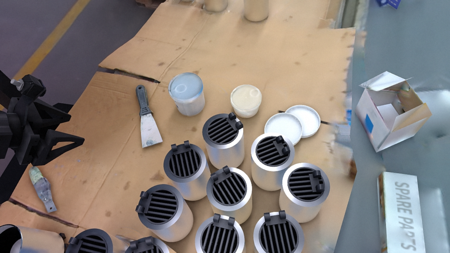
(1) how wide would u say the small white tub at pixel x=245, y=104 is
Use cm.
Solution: 7.3
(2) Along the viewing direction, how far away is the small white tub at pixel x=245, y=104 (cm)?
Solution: 73.2
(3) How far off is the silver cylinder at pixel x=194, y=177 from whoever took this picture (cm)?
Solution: 57.7
